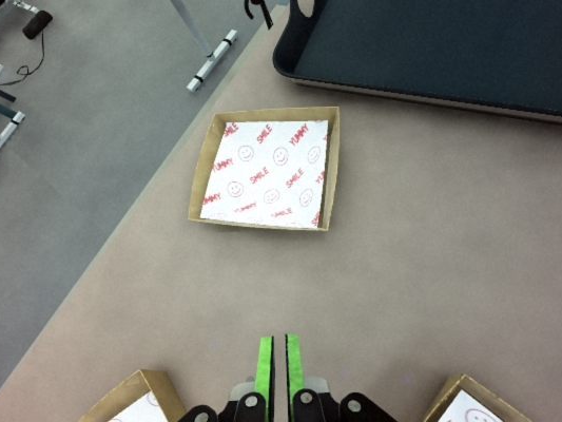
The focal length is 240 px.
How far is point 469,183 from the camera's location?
21.1 cm

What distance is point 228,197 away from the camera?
26.4cm

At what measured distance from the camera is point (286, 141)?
267mm

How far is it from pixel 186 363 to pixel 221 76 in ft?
5.921

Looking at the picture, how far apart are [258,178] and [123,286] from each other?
0.200 meters

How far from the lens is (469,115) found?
0.750 feet

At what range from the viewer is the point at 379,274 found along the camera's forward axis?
211 mm

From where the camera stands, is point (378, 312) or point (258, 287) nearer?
point (378, 312)

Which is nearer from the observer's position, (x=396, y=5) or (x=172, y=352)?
(x=172, y=352)

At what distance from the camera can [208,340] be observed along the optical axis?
0.778ft

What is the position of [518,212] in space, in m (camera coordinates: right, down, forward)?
(0.203, 0.001, 0.194)

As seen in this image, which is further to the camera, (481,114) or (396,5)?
(396,5)

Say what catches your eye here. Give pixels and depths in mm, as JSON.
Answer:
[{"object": "white printed paper", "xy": [251, 189], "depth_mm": 270}, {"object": "brown paper box", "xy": [208, 154], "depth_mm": 270}]

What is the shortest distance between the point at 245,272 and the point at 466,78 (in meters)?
0.303

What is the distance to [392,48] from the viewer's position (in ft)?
0.887

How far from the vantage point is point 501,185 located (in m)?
0.204

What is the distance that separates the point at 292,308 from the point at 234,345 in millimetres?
66

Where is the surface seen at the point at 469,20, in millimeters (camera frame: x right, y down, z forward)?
(209, -210, 253)
